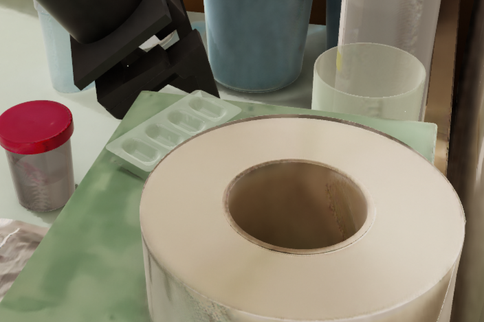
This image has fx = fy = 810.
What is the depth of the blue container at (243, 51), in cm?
60.2
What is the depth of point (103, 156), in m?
0.36
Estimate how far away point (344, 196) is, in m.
0.28
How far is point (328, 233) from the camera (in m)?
0.29
